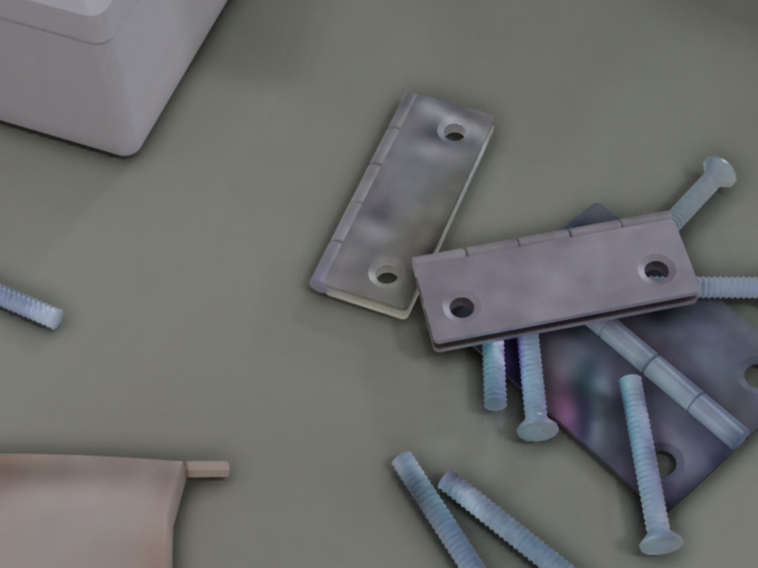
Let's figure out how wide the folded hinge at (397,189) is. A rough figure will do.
0.02 m
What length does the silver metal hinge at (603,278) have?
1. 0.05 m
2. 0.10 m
1.
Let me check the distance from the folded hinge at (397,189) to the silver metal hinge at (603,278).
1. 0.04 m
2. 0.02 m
1.
